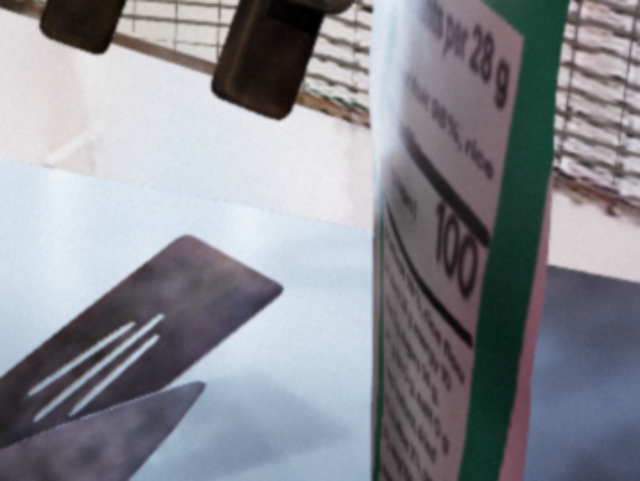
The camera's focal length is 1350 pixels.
depth check: the silver slotted turner @ (181, 275) vs the pointed cake server @ (74, 453), which is farther the silver slotted turner
What's nearer the camera in this picture, point (501, 104) or point (38, 266)? point (501, 104)
Estimate the camera's range to point (474, 413). Round it. approx. 15 cm
Say the depth of point (545, 51). Round it. approx. 13 cm
For my depth test, please say which of point (156, 465) and point (436, 359) is the farther object. point (156, 465)
Need depth of point (354, 266) from the camera. Round it. approx. 53 cm
